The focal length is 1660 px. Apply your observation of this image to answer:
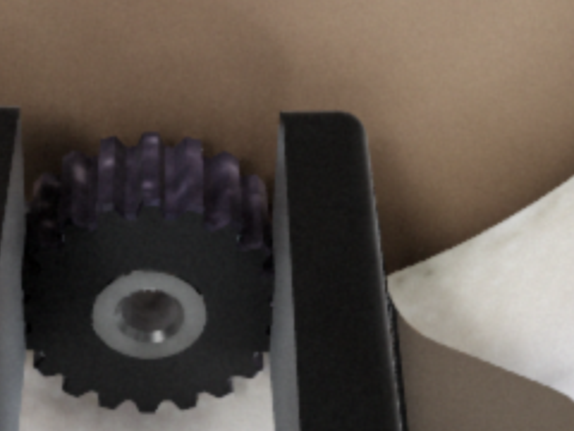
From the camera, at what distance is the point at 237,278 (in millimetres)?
130

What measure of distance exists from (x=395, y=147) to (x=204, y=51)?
0.061 ft

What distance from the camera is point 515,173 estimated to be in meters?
0.141

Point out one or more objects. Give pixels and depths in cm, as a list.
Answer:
- small black gear (123,245): 12.7 cm

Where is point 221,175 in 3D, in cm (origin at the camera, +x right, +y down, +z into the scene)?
(-0.5, -0.3, 13.1)

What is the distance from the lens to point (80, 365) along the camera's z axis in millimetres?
134

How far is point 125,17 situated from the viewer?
0.129 metres

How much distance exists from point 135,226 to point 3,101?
0.017 metres

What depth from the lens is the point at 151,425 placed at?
14.0 cm

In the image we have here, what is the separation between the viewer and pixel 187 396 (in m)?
0.137

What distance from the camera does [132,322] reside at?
13.3cm

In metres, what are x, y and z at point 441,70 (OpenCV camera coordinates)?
(0.012, -0.012, 0.134)

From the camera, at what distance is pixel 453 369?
0.107 m
